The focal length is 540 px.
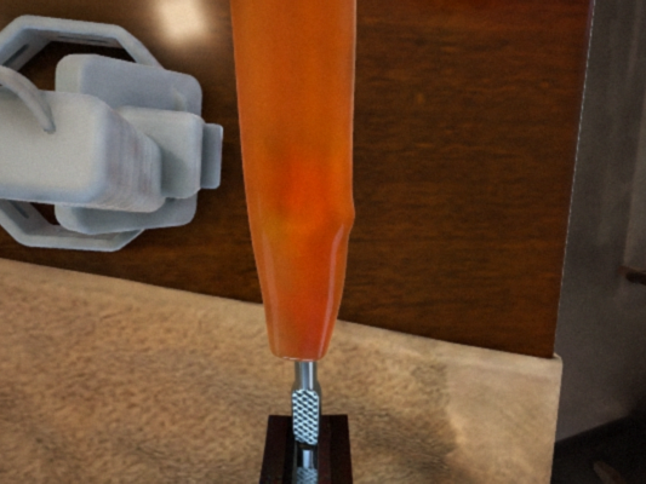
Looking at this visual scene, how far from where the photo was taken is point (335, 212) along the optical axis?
0.298 ft

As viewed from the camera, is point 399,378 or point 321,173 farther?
point 399,378

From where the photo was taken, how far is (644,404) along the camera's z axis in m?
1.209

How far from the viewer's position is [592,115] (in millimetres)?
1075

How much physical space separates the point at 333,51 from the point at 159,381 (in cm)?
22.3

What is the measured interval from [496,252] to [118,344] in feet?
0.624

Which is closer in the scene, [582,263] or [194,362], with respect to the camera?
[194,362]

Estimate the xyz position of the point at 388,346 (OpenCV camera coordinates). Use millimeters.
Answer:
(33, 52, 271)

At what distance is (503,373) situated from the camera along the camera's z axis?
28.3 cm

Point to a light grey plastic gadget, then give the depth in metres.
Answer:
[108, 154], 0.134 metres

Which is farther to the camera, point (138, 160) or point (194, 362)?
point (194, 362)

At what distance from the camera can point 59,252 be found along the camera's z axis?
0.254 meters

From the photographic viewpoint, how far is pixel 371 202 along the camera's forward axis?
0.867ft

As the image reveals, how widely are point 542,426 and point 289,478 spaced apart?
8.76 inches

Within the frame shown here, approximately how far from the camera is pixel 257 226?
0.094m

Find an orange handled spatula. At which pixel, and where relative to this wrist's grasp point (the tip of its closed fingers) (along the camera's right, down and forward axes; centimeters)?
[315,75], offset (0.3, -7.5, -5.6)

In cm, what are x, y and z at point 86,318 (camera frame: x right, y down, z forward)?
(-11.0, 3.6, 25.5)

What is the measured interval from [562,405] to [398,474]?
105.1 centimetres

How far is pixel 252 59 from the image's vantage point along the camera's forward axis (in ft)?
0.264
